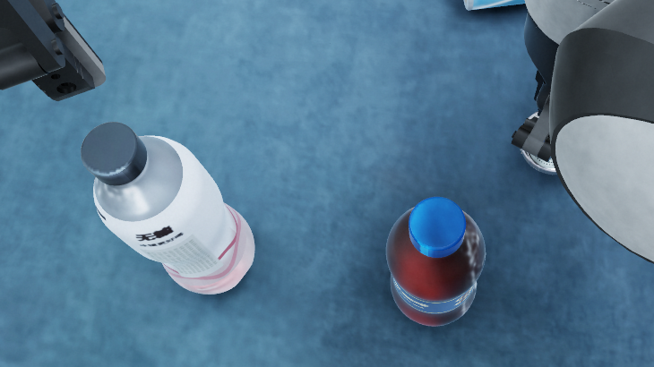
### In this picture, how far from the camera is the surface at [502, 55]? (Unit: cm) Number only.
58.8

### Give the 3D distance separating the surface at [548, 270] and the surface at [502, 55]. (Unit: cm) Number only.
18.1

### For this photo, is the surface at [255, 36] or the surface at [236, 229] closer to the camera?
surface at [236, 229]

